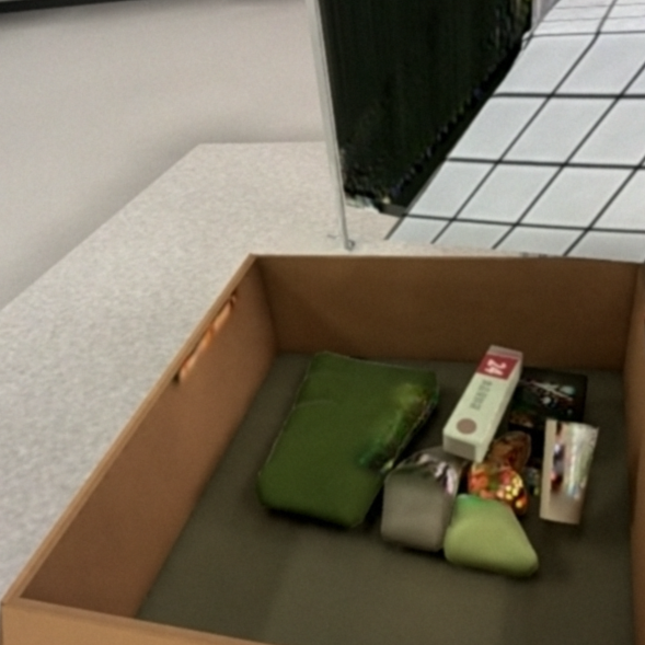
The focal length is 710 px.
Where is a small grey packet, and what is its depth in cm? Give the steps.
Position in the image: (415, 525)
Edge pixels: (384, 482), (452, 506)
Apparent size = sqrt((452 - 384)**2 + (506 - 482)**2) = 72 px
Real size ~ 6.3 cm
Depth = focal length * real size / apparent size = 710 * 6.3 / 72 = 62.1 cm
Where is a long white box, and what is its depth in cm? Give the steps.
Position in the image: (481, 413)
Edge pixels: (463, 393), (504, 411)
Apparent size = sqrt((504 - 463)**2 + (411 - 393)**2) = 45 px
Real size ~ 4.2 cm
Depth = focal length * real size / apparent size = 710 * 4.2 / 45 = 66.3 cm
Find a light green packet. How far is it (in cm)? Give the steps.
Position in the image: (471, 537)
Edge pixels: (449, 526), (529, 543)
Apparent size = sqrt((529 - 449)**2 + (543 - 526)**2) = 82 px
Real size ~ 6.3 cm
Depth = focal length * real size / apparent size = 710 * 6.3 / 82 = 54.5 cm
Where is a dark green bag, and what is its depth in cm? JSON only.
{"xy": [331, 441], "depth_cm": 65.4}
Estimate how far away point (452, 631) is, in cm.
53.9
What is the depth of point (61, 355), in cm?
151.5
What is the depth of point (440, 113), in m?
1.321
